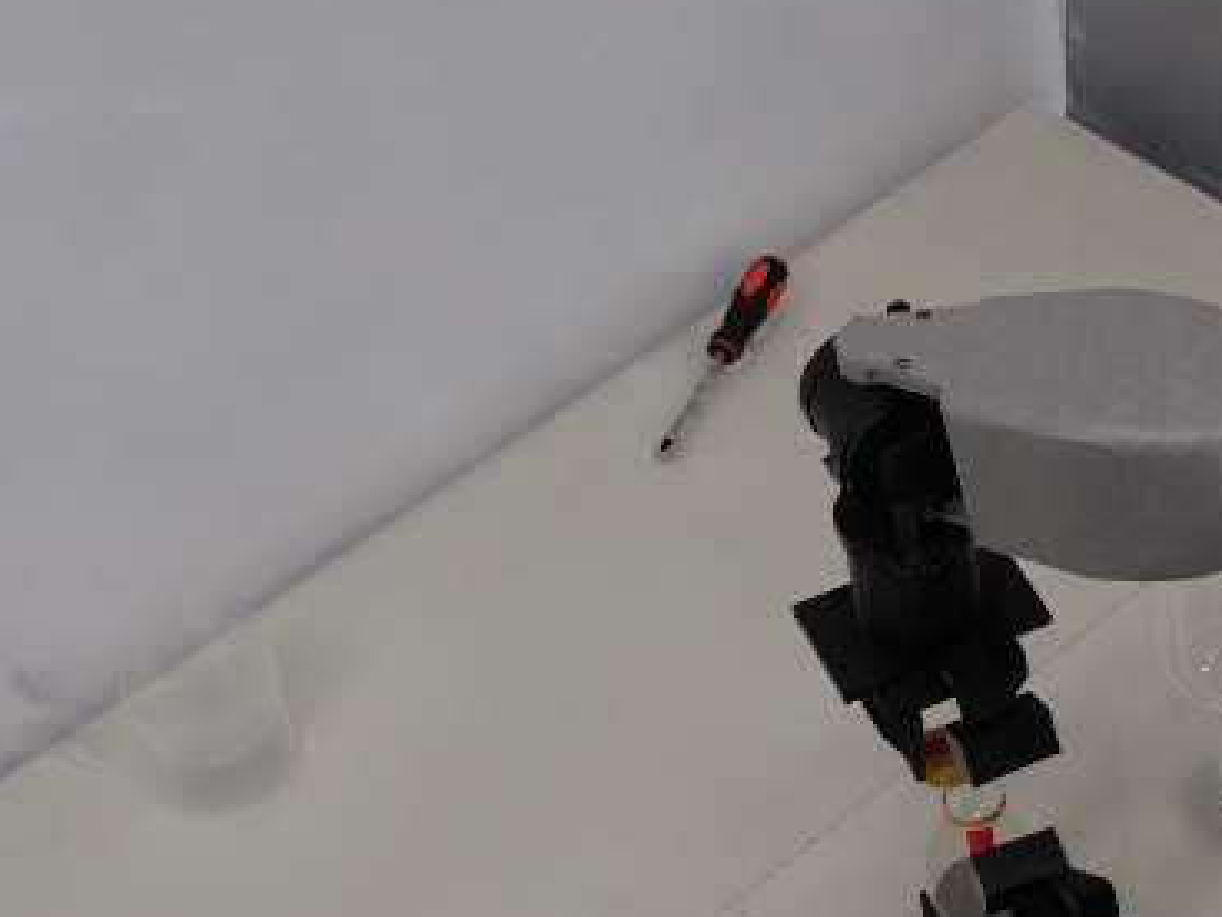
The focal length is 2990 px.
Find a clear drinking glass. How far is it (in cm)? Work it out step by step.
Location: (190, 722)
Opposite edges: (172, 625), (258, 796)
Span in pixels = √((258 - 172)² + (796 - 625)²) = 191 px
True span ≈ 10.9 cm
Depth = focal length · true span / span in pixels = 2990 · 10.9 / 191 = 170.6 cm
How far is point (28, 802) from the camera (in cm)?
171.3
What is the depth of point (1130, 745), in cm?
165.7
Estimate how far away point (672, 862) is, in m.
1.628
